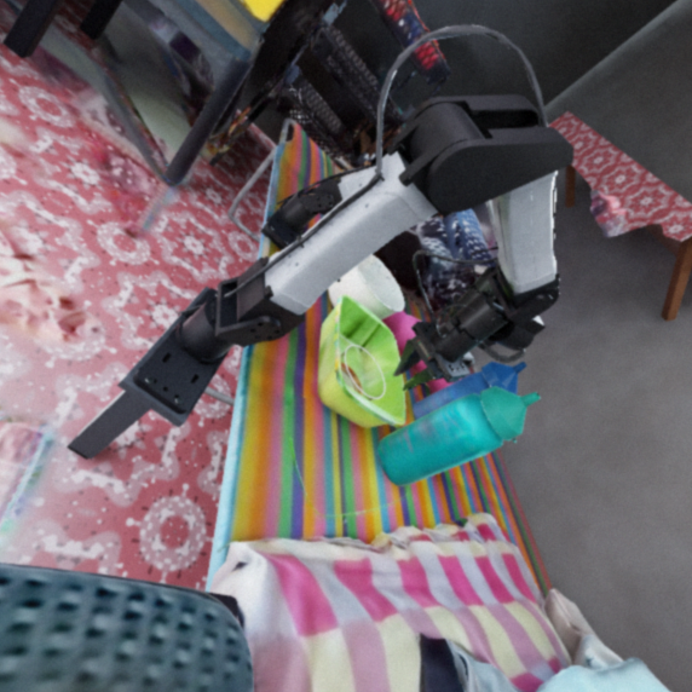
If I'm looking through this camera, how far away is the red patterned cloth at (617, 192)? About 100.3 centimetres from the camera.
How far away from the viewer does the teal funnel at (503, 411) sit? It's 59.8 centimetres away.
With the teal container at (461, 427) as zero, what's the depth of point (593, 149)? It's 50.5 centimetres farther away.
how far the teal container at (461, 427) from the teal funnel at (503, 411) They're about 6.8 centimetres apart.
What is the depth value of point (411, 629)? Around 49.3 centimetres.
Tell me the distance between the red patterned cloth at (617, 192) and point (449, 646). Roughly 108.6 centimetres in a straight line.
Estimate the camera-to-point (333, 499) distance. 59.1 centimetres from the camera.
